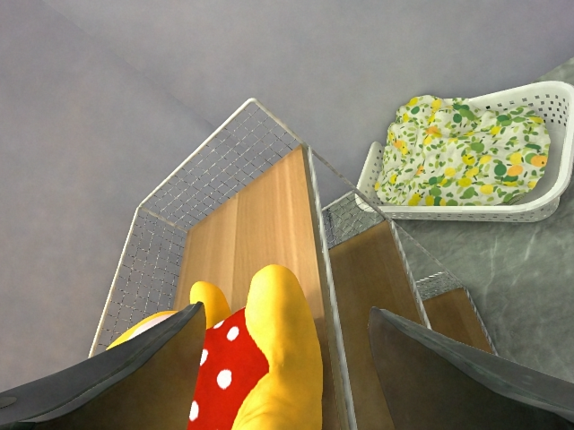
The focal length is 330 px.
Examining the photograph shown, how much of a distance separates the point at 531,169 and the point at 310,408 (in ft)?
1.788

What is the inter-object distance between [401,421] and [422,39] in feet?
2.143

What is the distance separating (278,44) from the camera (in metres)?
0.585

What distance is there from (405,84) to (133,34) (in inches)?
19.88

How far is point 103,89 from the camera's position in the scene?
513 mm

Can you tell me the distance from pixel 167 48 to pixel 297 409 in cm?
61.4

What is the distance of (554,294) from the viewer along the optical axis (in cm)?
48.8

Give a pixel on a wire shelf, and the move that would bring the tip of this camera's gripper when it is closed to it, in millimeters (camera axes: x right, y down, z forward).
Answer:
(341, 356), offset (32, 53, 86)

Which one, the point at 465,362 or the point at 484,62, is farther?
the point at 484,62

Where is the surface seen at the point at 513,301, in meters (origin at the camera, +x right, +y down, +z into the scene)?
(0.336, 0.129, 0.516)

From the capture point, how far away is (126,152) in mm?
484

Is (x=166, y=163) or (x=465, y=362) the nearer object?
(x=465, y=362)

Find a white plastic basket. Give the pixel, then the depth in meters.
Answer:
(544, 201), 0.468 meters

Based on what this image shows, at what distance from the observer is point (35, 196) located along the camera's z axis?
1.165ft

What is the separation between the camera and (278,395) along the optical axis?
145mm

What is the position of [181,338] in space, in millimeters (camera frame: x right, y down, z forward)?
(-29, 33, 89)

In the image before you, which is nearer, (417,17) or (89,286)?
(89,286)

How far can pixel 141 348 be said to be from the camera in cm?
7.1

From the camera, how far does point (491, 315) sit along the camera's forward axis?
526 mm

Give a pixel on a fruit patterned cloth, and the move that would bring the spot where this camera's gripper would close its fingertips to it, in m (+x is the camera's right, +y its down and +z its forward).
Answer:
[421, 141], offset (0.256, -0.170, 0.539)
